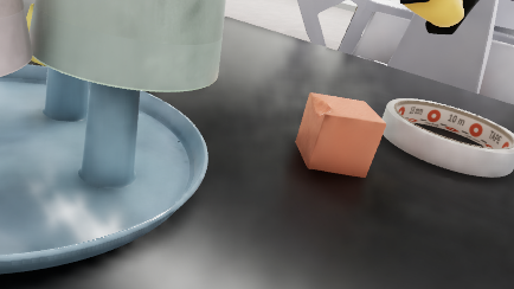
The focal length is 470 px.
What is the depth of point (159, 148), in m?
0.241
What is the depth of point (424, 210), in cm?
23.9
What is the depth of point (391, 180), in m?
0.263
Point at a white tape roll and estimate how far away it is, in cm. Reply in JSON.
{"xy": [448, 155], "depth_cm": 28.8}
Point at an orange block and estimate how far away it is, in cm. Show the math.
Pixel: (331, 132)
Opposite edges: (299, 128), (378, 142)
Size in the image = √((378 − 299)² + (142 − 128)²) = 80 px
Actual size ≈ 4.6 cm
Depth = focal length × actual size ÷ size in the image = 470 × 4.6 ÷ 80 = 27.0 cm
